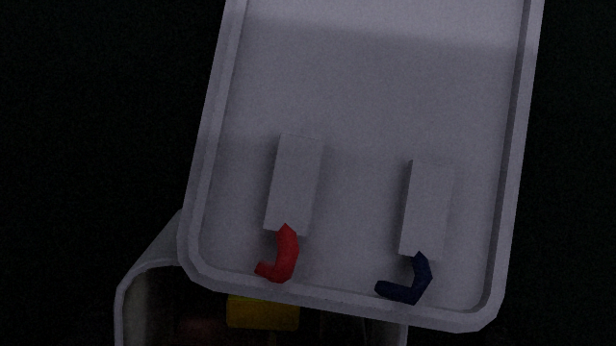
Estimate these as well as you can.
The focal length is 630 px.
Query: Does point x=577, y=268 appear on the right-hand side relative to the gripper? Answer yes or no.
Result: Yes.
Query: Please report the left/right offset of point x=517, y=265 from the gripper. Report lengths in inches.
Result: Close to 1.3 inches to the right.
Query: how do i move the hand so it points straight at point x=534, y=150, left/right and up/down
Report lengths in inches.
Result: Jog 1.4 inches to the right and 1.2 inches up.
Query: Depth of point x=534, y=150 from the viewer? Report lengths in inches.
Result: Point x=534, y=150 sits about 3.6 inches away.
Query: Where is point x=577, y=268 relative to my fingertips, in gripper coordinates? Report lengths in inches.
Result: The fingertips will meet point x=577, y=268 after a gripper-frame move of 1.7 inches to the right, 0.4 inches up and 0.2 inches forward.
